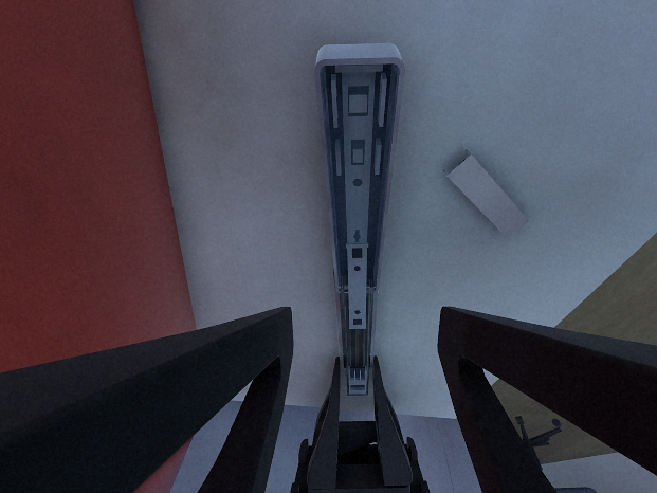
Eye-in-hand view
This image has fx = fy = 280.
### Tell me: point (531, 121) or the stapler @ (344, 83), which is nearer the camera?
the stapler @ (344, 83)

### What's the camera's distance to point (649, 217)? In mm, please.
133 mm

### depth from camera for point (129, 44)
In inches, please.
3.9 in

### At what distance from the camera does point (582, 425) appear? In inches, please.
1.2 in

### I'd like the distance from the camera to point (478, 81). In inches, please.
4.1 in

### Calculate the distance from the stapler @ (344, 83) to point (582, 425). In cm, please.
8.5 cm

